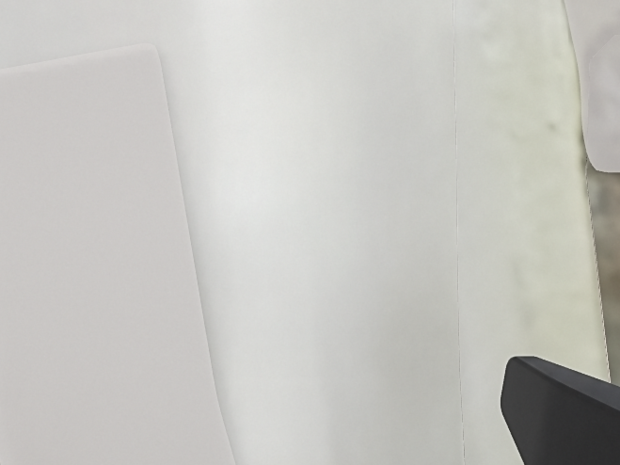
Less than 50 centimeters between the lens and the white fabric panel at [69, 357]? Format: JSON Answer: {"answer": true}
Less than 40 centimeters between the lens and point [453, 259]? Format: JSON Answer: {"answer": true}
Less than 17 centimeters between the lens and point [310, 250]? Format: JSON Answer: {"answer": false}
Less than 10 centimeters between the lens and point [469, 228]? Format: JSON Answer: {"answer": false}
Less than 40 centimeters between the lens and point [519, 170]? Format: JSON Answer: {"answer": true}
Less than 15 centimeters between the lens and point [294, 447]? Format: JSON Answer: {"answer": false}
